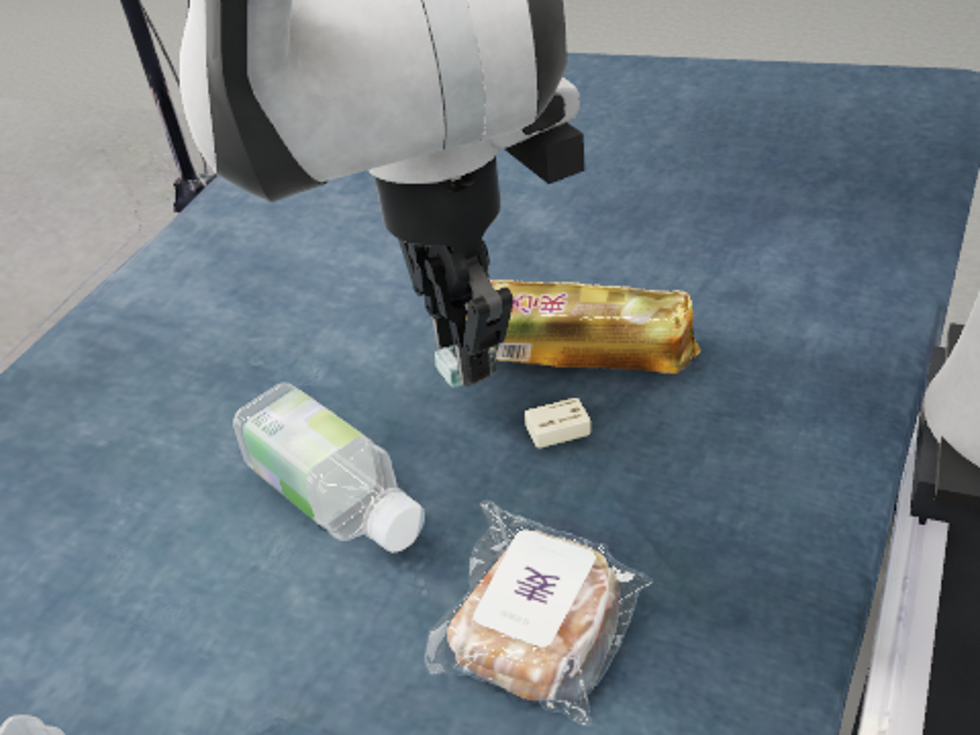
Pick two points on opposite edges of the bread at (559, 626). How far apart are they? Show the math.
True size ≈ 8.9 cm
Edge pixels: (469, 590), (618, 650)
Apparent size = √((618 - 469)² + (650 - 590)²) = 161 px
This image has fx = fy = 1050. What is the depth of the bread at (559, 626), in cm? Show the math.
Depth = focal length · true size / apparent size = 1050 · 8.9 / 161 = 58.0 cm
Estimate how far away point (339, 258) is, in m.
0.96
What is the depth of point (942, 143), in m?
0.96
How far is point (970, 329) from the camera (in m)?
0.66
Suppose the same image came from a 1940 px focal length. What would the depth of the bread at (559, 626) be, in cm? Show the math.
Depth = focal length · true size / apparent size = 1940 · 8.9 / 161 = 107.2 cm
